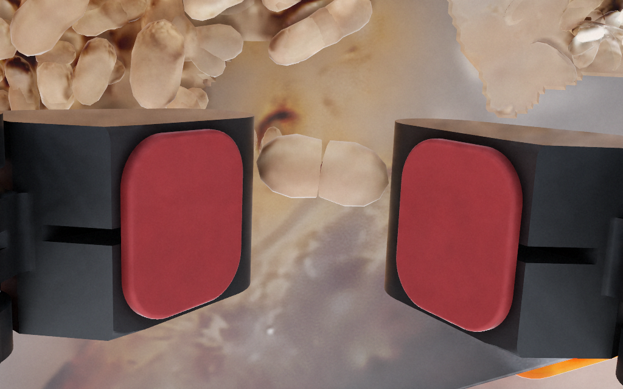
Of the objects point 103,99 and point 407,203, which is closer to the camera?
point 407,203

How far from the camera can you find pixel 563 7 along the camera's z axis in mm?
264

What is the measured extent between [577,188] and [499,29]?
0.541 ft

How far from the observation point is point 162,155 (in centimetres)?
12.1

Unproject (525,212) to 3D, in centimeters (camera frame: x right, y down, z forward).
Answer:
(3.7, 0.3, 11.7)

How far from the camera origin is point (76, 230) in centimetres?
12.4

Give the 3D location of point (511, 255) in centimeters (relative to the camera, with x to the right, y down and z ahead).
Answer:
(3.5, 1.1, 11.9)

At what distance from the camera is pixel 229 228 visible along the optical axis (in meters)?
0.139

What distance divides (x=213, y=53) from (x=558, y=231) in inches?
6.88

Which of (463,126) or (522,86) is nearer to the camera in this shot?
(463,126)

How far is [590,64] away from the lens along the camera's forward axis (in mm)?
268

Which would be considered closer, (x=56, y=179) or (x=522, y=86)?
(x=56, y=179)

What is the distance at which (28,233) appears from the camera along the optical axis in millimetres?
119

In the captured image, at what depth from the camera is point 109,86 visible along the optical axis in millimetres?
264

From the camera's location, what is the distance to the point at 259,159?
0.502 feet

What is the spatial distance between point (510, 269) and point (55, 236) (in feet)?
0.261
